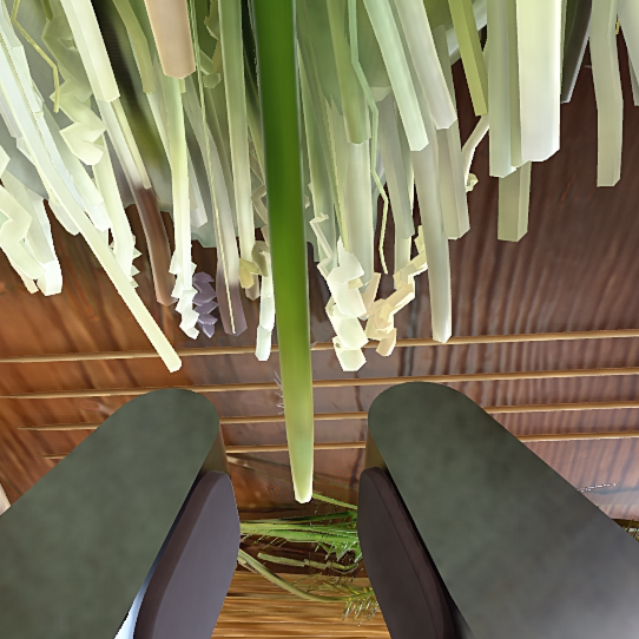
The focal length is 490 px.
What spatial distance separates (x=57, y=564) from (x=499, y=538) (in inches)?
2.41

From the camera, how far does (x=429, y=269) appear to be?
0.094 metres

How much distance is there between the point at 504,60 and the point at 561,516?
2.45 inches

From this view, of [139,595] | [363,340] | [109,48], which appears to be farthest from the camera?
[363,340]

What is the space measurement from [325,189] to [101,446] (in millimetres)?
65

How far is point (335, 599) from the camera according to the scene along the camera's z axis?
8.41 inches

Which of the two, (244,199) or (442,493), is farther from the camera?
(244,199)

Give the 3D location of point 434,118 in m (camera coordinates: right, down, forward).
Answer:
(0.015, -0.027, 0.067)

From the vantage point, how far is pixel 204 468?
0.080 metres

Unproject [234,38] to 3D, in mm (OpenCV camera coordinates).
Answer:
(-14, -45, 80)

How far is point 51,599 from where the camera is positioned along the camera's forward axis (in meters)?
0.062

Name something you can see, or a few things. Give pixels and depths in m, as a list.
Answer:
- tan skewer (532, 336): 0.154 m
- loose green onion leaves (258, 528): 0.200 m

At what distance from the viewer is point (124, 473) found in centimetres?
7.8

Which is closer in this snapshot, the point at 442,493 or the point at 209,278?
the point at 442,493

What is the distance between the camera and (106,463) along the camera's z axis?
0.260ft

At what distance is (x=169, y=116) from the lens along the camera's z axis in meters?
0.092

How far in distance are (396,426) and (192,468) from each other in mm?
35

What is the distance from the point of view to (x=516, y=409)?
17.3 centimetres
